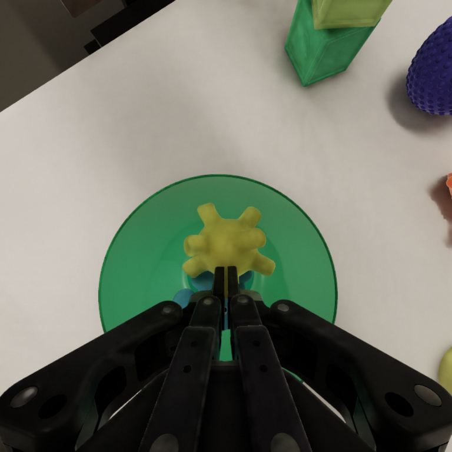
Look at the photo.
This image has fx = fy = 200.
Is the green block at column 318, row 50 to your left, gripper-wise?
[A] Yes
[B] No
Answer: B
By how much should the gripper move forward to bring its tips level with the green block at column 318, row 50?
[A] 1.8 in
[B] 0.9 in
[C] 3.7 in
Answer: C
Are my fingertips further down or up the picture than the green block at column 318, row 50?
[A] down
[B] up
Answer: A
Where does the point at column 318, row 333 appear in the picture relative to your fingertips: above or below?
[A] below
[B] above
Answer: A
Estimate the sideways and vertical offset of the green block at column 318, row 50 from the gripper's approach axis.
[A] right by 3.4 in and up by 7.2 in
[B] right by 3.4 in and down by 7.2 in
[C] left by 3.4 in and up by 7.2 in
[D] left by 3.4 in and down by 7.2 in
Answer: A
